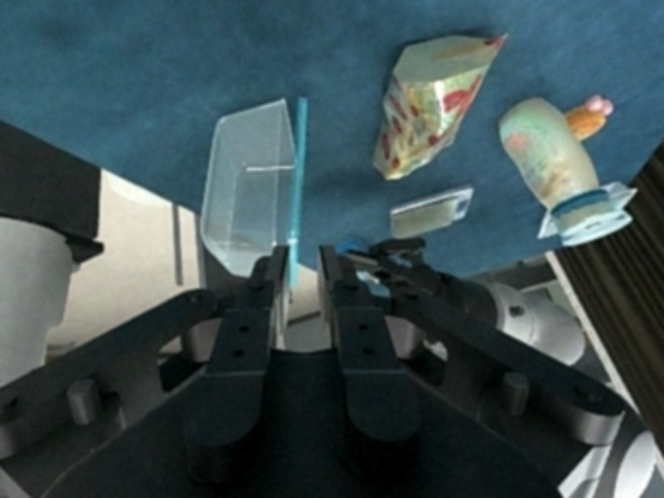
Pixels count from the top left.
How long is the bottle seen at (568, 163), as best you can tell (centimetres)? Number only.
10.8
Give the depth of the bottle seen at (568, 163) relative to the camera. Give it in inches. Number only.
12.8
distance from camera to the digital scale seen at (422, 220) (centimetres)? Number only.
55.1
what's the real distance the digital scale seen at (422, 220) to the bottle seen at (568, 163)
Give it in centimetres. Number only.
23.9
